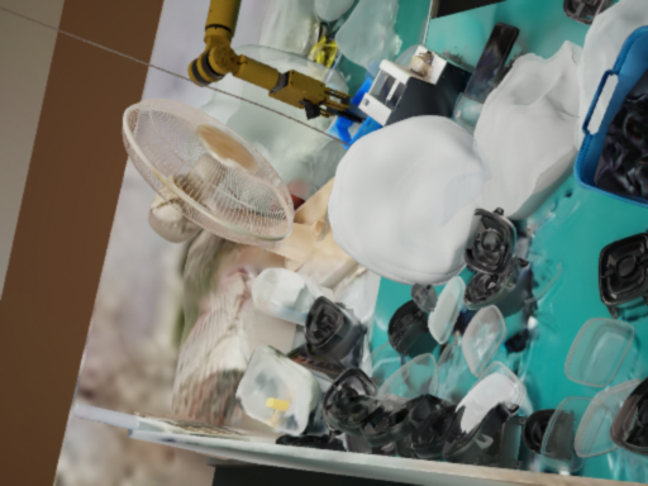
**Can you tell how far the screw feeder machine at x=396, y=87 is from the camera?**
Maybe 3.09 m.

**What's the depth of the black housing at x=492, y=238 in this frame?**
2.76 m or so.

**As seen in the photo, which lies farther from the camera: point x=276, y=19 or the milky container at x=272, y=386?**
That would be point x=276, y=19.

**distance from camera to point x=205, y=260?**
About 3.35 m from the camera.

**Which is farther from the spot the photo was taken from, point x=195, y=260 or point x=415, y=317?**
It would be point x=195, y=260.

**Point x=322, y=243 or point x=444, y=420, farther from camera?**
That would be point x=322, y=243.

